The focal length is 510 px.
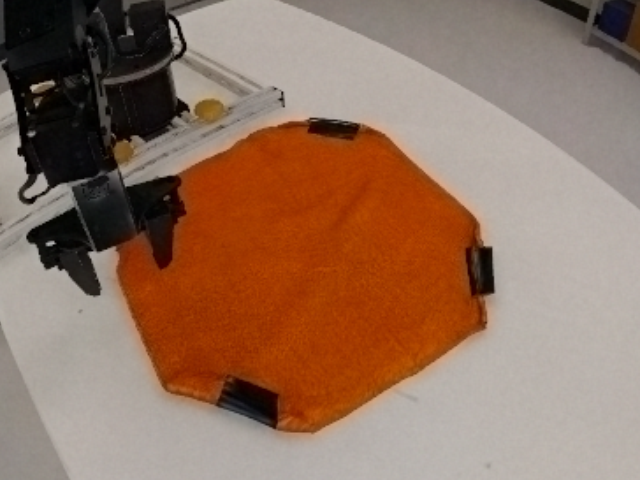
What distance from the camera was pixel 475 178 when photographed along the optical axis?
0.480 m

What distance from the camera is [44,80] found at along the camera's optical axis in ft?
0.736

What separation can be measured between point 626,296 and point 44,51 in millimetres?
453

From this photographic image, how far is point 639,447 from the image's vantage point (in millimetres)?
299

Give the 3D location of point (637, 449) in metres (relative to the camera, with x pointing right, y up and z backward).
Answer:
(0.237, -0.132, -0.298)

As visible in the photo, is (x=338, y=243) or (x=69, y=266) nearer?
(x=69, y=266)

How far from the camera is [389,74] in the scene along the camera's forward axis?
0.615 m

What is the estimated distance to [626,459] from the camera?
11.52 inches

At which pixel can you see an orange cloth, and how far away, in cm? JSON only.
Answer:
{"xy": [343, 257], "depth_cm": 39.8}

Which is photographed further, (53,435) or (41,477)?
(41,477)

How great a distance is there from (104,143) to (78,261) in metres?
0.096

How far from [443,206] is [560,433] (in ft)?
0.709

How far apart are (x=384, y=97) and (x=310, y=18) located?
25.6 cm

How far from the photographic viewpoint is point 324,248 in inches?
15.93

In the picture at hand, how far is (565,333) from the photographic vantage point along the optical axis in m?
0.363

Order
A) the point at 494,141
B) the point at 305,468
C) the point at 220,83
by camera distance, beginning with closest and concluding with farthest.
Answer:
the point at 305,468, the point at 494,141, the point at 220,83

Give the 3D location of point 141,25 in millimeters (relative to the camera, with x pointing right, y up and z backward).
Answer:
(-156, 209, -434)

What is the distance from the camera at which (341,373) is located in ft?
1.082
